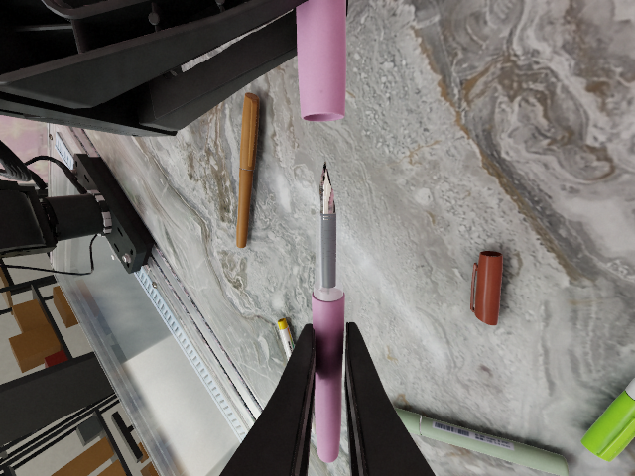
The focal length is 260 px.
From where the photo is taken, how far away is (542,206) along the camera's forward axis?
13.0 centimetres

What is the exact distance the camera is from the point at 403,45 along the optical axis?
0.480ft

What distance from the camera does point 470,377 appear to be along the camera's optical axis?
0.561ft

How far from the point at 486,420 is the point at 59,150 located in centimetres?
75.6

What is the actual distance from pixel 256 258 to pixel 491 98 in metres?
0.221

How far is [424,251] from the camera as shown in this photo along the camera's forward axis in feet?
0.551

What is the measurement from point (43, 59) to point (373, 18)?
16.1 cm

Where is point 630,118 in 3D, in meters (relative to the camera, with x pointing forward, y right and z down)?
(0.108, 0.132, -0.051)

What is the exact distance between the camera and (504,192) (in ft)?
0.450

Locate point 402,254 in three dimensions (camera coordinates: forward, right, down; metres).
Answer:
(0.176, 0.059, 0.011)

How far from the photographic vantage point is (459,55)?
13.4 centimetres

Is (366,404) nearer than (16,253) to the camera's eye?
Yes

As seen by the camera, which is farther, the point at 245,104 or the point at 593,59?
the point at 245,104

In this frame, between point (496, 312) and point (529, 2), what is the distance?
15.2 cm

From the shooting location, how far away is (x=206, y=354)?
377 mm

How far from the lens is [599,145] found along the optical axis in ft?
0.376

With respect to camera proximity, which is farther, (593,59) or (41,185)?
(41,185)
